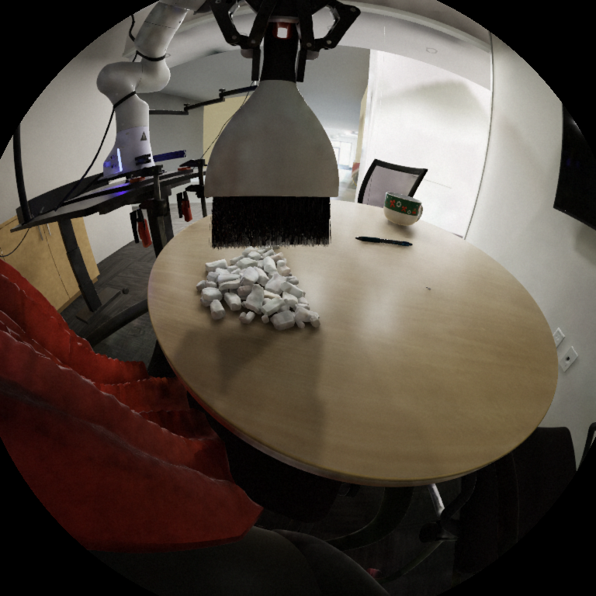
[request] Given the mug near [395, 210] and the spot at [370, 428], return the one farther from the camera.
[reply] the mug near [395, 210]
[request] Depth estimate for the spot at [538, 365], please.
[reply] 7 inches
[request] Tell me the distance from the camera to the spot at [477, 442].
[reply] 5 inches
[request] distance from the mug near [395, 210] to the spot at [467, 291]?
[reply] 14 inches
[request] Identify the one closer to the camera: the spot at [365, 387] or the spot at [309, 303].
[reply] the spot at [365, 387]
